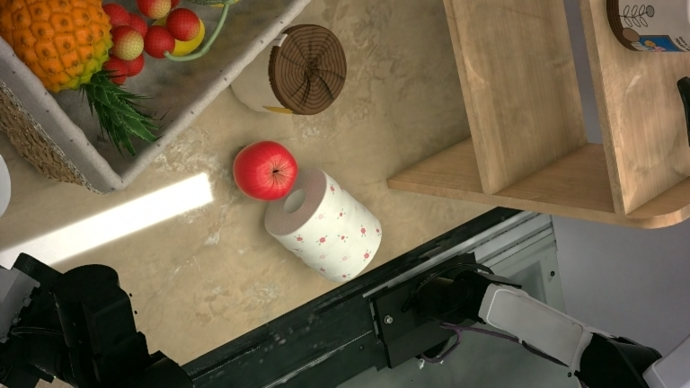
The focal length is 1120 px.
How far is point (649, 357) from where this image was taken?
4.504 feet

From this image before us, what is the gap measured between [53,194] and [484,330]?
617mm

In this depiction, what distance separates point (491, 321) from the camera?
5.002ft

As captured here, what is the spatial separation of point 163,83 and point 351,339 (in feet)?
1.668

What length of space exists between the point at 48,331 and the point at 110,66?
1.101 ft

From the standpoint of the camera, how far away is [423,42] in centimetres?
163.9

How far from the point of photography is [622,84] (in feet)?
4.126

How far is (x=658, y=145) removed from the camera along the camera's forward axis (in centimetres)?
130.9

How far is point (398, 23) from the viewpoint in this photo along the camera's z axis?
1.606 meters

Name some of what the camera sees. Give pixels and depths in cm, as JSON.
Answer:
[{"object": "red apple", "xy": [265, 175], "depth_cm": 141.0}, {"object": "white toilet paper roll", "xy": [340, 228], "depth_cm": 144.7}, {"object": "orange pineapple", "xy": [47, 47], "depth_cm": 109.6}]

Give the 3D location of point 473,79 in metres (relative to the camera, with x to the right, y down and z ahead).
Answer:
(0.163, -0.145, 1.413)

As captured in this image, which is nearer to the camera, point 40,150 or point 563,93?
point 40,150

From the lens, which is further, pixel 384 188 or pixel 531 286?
pixel 531 286

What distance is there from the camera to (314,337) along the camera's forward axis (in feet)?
5.148

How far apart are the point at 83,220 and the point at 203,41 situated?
25.8 centimetres

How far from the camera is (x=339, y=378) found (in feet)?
5.249

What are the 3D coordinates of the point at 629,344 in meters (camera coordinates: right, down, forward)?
(0.351, 0.186, 1.380)

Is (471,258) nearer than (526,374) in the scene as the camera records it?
Yes
